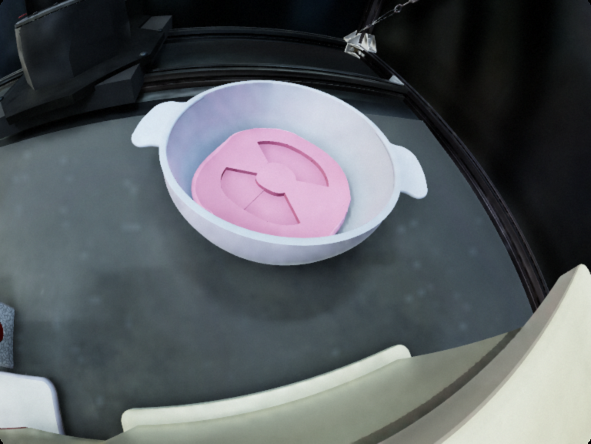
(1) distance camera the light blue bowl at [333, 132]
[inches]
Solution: 6.5
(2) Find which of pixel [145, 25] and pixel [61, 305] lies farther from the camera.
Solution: pixel [145, 25]
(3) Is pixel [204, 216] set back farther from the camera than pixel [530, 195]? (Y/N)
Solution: N.
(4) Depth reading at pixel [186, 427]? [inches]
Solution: 2.7
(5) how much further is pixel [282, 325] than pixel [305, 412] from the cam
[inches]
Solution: 2.1
